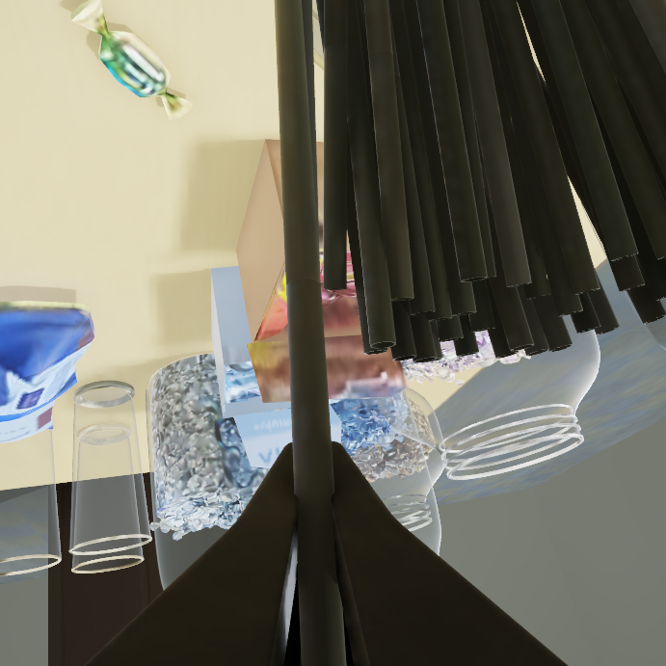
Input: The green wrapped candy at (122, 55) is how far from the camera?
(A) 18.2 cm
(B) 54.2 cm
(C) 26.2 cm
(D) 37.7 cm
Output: (C)
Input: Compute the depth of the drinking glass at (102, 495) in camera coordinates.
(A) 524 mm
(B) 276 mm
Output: (A)
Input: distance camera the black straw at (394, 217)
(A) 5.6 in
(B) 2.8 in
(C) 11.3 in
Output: (A)
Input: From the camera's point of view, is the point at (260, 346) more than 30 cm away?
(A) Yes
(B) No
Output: (A)
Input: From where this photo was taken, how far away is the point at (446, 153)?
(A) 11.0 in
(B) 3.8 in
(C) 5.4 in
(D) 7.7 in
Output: (C)
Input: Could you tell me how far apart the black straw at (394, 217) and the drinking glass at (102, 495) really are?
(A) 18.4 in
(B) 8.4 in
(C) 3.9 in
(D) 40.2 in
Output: (A)
